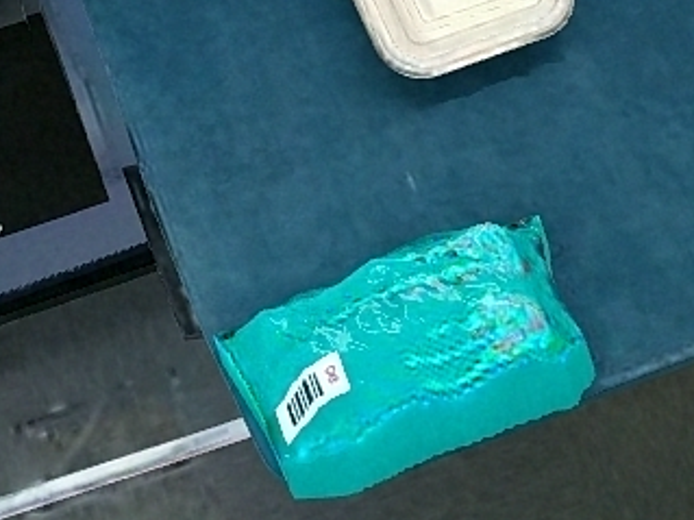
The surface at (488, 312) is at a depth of 918 mm.
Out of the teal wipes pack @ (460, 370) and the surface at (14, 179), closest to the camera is the teal wipes pack @ (460, 370).
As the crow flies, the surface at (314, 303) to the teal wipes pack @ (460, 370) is 91 mm.
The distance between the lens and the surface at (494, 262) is 931 mm.
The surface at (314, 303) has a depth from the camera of 925 mm.
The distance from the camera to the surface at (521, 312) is 919 mm.
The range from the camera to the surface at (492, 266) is 930 mm.
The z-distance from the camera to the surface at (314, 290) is 953 mm.
